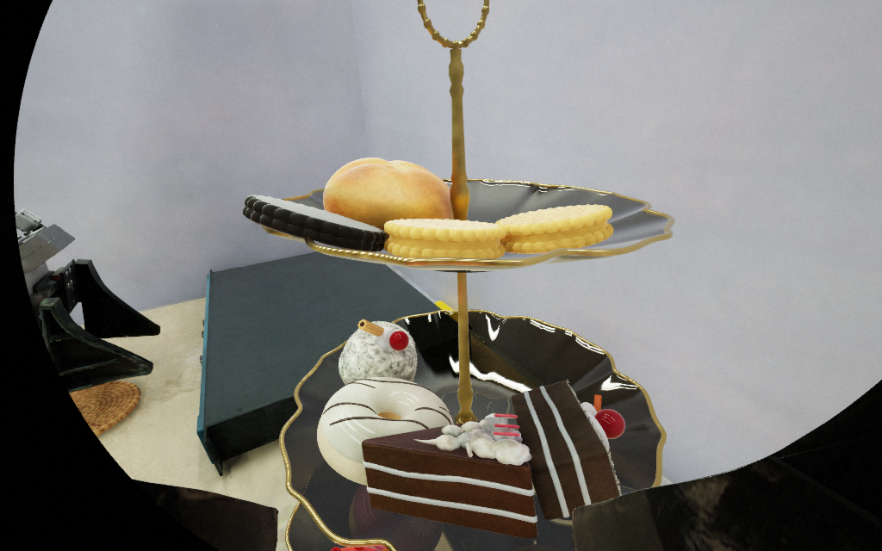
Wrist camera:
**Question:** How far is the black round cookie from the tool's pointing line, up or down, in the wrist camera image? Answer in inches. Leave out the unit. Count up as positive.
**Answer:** +2.8

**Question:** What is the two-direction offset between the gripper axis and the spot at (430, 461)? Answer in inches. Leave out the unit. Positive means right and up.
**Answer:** (-0.1, -1.0)

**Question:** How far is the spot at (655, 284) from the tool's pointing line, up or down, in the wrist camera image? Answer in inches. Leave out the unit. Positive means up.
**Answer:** +1.1

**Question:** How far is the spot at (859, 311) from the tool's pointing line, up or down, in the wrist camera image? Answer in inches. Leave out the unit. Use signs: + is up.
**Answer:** +1.1

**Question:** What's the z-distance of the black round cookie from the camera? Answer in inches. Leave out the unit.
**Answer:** 5.0

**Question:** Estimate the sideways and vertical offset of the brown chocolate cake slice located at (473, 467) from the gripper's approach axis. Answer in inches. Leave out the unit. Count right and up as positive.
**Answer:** (+0.6, -1.0)

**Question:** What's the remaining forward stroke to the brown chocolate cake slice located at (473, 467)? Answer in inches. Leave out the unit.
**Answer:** 2.1

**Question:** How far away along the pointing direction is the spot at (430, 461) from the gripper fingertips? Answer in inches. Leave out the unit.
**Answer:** 2.2

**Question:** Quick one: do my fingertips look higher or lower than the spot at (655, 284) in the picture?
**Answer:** lower

